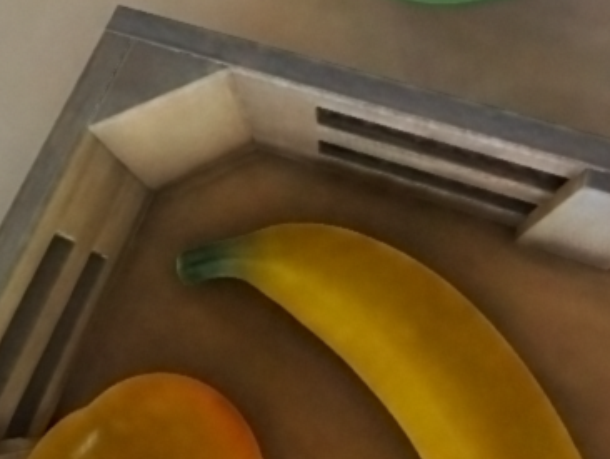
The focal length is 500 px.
the point at x=237, y=85 distance from lens - 14.3cm
foreground pick, the point at x=100, y=302 vs the yellow orange fruit seen at x=165, y=456 - the yellow orange fruit seen at x=165, y=456
depth to the point at x=445, y=312 - 12.6cm
